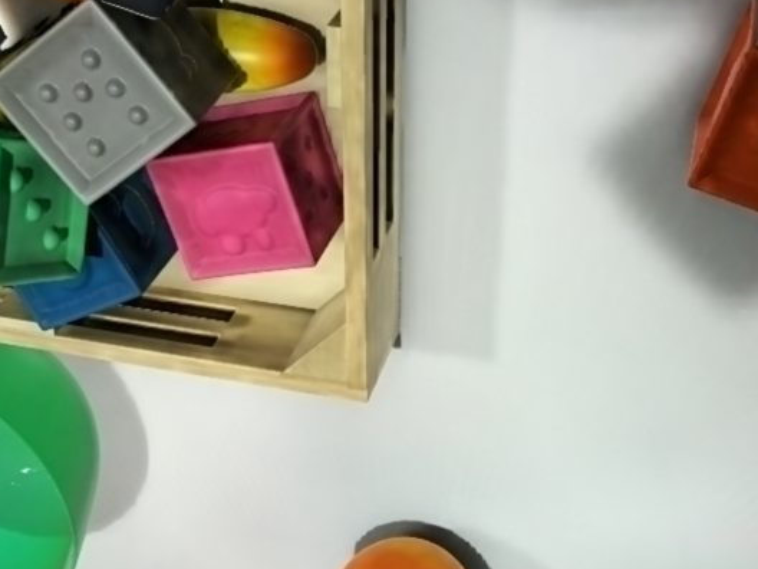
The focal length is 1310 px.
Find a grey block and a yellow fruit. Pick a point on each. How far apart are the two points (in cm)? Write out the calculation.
Grey block: pixel (101, 115), depth ≈ 44.7 cm
Yellow fruit: pixel (293, 51), depth ≈ 48.3 cm
Offset across the image ≈ 6.9 cm
Depth offset = 48.3 − 44.7 = 3.6 cm
Total distance = √(offset across the image² + depth offset²) = √(6.9² + 3.6²) = 7.8 cm
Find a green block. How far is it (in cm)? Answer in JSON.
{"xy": [15, 216], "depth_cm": 46.7}
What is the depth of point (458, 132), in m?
0.51
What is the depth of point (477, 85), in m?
0.50
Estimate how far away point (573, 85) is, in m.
0.49
